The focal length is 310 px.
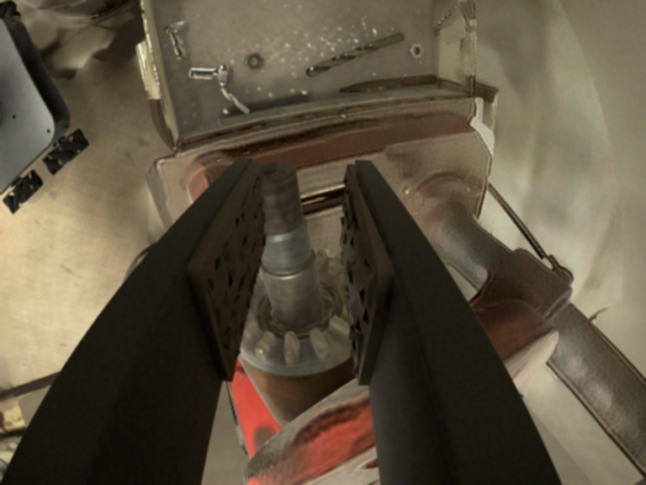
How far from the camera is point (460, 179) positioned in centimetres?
28.8

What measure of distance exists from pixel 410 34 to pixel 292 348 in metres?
0.33

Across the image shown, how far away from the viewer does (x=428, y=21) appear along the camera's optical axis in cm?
28.0

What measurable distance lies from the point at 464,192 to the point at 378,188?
0.27 metres

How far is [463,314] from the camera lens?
29 millimetres

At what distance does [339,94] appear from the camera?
0.970ft

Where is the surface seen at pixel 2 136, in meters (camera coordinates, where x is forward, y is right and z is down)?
(0.531, -0.962, -0.317)

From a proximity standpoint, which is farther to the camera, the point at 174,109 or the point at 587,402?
the point at 174,109

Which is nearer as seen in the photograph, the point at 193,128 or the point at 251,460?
the point at 251,460

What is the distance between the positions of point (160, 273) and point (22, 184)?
1.32m

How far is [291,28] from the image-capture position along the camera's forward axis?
24.1cm

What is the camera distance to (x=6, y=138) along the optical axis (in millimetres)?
542

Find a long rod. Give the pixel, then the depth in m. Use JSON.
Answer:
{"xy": [416, 79], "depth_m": 0.303}

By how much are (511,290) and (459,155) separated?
143mm

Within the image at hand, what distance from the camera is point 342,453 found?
82mm

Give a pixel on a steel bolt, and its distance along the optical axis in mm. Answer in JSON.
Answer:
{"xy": [172, 28], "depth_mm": 189}

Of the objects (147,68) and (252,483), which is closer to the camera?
(252,483)

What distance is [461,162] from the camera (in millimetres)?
276

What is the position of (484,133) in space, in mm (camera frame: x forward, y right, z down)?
(269, 161, -109)
